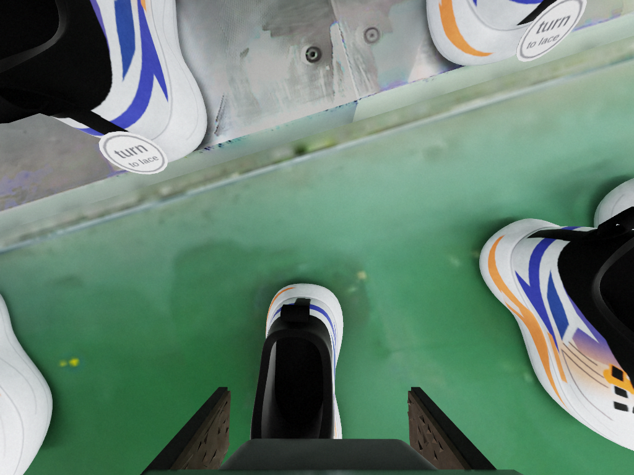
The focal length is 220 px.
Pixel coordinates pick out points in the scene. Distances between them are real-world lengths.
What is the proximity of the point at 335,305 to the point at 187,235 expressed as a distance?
0.198 meters

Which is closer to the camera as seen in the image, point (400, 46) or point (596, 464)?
point (400, 46)

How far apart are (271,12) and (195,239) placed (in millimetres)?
249

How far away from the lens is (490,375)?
0.264 m

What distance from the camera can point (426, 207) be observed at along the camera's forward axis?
0.255 meters

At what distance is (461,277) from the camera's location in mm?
259

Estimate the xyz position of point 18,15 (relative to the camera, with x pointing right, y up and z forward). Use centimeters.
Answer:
(-18.3, 13.6, 13.3)

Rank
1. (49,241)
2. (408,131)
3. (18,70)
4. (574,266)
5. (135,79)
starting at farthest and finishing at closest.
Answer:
1. (49,241)
2. (408,131)
3. (574,266)
4. (135,79)
5. (18,70)

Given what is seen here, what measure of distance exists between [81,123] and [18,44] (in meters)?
0.052

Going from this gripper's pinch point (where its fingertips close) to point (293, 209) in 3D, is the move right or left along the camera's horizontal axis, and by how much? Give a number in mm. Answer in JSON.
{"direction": "left", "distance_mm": 30}

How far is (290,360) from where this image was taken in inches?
8.70

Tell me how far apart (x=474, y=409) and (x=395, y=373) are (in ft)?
0.348

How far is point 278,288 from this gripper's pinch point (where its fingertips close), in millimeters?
178

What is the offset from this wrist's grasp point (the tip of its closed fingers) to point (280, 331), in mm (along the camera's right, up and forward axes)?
(-27, 16, 54)

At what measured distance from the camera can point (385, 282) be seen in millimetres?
262

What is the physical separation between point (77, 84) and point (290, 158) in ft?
0.564

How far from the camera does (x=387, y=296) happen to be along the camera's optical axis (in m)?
0.263

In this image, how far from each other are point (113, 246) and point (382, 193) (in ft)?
1.110

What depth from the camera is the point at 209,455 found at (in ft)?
0.258

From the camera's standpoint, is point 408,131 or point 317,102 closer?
point 317,102

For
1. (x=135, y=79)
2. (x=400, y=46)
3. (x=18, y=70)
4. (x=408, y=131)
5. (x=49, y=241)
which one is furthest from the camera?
(x=49, y=241)

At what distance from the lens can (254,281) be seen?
0.268m

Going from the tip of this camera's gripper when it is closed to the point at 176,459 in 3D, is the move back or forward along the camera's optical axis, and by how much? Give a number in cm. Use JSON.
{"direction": "back", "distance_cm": 3.4}

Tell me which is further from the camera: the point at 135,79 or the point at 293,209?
the point at 293,209

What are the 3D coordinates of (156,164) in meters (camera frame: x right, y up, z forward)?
(-0.125, 0.057, 0.170)

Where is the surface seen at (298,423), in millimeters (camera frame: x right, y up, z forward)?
(-19, -187, 219)

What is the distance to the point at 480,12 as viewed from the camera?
16.1 centimetres
